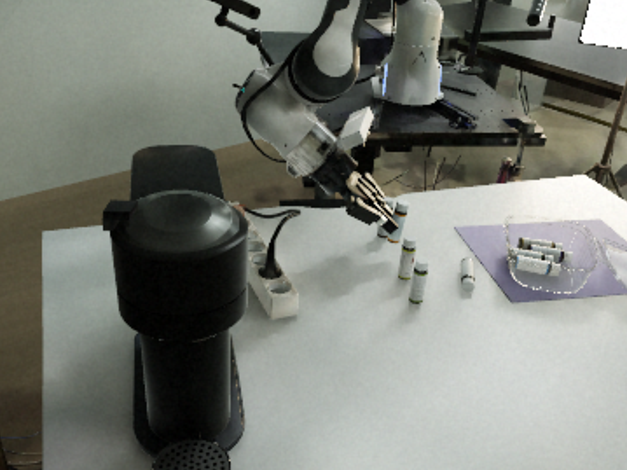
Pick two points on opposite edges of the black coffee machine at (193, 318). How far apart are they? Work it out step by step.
True span ≈ 11.5 cm
Endpoints: (131, 328), (244, 311)
Span in the image = √((244 - 131)² + (328 - 311)²) = 114 px
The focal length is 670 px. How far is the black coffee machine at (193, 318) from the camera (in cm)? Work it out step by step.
Distance = focal length × true span / span in the image = 670 × 11.5 / 114 = 67.6 cm
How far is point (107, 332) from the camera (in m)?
0.990
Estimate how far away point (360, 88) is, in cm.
188.9
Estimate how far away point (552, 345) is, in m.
1.025
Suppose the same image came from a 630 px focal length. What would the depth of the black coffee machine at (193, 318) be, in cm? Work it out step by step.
Distance = focal length × true span / span in the image = 630 × 11.5 / 114 = 63.6 cm
